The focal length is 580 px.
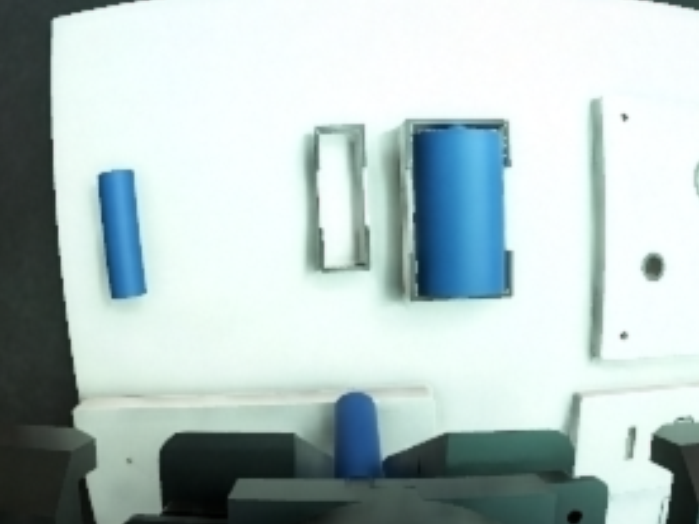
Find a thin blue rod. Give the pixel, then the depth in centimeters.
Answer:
(117, 249), 20.7 centimeters

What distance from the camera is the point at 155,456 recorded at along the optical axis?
21.7 centimetres

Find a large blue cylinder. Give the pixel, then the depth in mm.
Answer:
(464, 256), 193 mm

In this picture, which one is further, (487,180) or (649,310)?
(649,310)

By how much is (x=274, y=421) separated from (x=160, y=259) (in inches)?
3.12

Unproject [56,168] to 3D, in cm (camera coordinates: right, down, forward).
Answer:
(-12.1, -4.2, 21.8)

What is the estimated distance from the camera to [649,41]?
0.22m

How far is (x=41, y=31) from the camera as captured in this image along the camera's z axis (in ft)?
0.71

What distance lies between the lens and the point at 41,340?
0.23 m

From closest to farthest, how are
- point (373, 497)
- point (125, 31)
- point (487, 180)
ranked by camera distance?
point (373, 497) < point (487, 180) < point (125, 31)

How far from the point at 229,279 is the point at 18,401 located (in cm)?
12.2

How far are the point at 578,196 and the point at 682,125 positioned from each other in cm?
5.8

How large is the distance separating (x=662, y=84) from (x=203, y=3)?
0.20 metres

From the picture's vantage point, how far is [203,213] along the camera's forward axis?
0.727 feet

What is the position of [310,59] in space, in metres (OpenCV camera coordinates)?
(-0.015, -0.080, 0.217)

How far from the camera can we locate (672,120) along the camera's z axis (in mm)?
213

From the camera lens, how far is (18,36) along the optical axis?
217 millimetres

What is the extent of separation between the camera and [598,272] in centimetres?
22.4

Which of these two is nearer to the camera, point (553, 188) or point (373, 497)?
point (373, 497)
